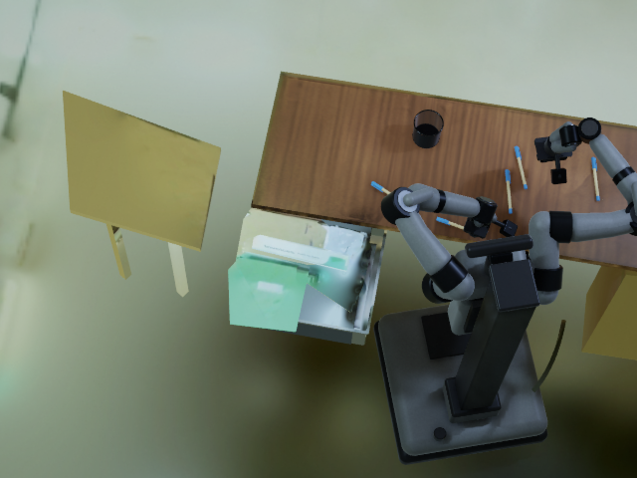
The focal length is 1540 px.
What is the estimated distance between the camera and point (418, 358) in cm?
496.2

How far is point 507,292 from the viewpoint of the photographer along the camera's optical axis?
3955 millimetres

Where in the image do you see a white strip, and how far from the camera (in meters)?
(311, 252), 4.501 meters

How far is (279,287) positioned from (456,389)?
28.84 inches

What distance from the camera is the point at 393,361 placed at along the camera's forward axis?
4.961 meters

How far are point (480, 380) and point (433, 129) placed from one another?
2.511 feet

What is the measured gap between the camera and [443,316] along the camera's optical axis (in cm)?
501.2

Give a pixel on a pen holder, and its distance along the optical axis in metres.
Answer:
[429,129], 4.650 metres

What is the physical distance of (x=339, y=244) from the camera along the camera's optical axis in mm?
4539

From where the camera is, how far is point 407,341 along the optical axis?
196.23 inches

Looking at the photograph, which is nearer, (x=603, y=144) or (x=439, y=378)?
(x=603, y=144)

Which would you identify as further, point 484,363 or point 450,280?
point 484,363

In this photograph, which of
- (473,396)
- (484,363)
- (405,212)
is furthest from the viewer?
(473,396)

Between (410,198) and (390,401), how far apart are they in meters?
1.139

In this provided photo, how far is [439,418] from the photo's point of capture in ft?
16.039

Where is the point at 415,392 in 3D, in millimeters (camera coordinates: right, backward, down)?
(309, -4919, 490)

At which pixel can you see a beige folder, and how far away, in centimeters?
[271,225], 454.8 centimeters

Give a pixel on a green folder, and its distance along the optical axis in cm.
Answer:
[276,282], 447.8 cm

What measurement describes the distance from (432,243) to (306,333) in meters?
0.625

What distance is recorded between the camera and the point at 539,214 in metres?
4.209

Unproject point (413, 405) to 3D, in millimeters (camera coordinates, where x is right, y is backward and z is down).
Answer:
(302, -4903, 530)
